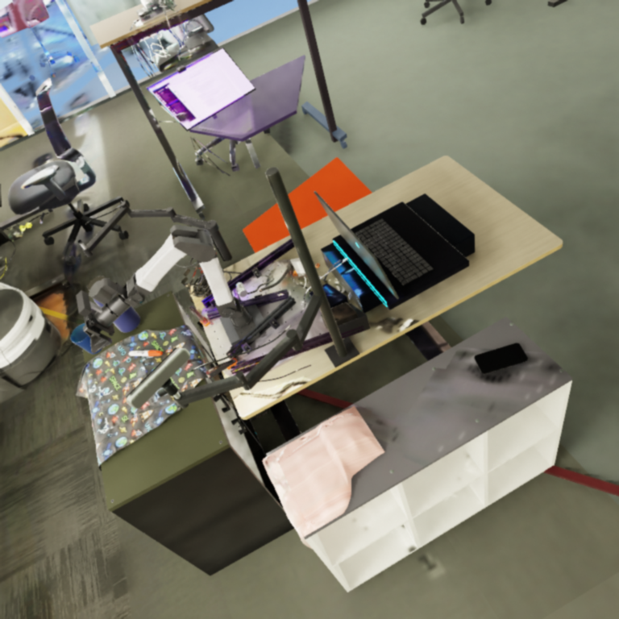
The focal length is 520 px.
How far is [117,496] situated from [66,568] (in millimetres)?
1027

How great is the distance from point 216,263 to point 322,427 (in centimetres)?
59.7

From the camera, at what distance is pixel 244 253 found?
3.304 metres

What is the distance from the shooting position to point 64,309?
340.9cm

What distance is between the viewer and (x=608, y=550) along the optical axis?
1.774 metres

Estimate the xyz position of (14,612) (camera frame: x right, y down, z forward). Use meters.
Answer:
(-1.229, 1.266, 2.166)

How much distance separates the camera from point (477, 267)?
5.758ft

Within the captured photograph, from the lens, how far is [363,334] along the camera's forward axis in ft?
5.586

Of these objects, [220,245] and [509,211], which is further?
[220,245]

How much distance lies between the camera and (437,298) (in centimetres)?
171.7

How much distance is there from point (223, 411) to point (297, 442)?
0.979 feet

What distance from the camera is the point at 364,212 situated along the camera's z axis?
2092 millimetres

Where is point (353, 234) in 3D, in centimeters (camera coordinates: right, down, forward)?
(12.9, -21.8, 152.0)

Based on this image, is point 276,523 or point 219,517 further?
point 276,523

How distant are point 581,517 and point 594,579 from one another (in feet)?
0.675

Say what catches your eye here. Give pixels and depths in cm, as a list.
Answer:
- pink cloth (298, 484): 153.2 cm
- phone (514, 356): 162.4 cm
- laptop computer (391, 265): 170.1 cm

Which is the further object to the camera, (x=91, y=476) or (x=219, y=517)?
(x=91, y=476)

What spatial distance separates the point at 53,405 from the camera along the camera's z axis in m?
2.873
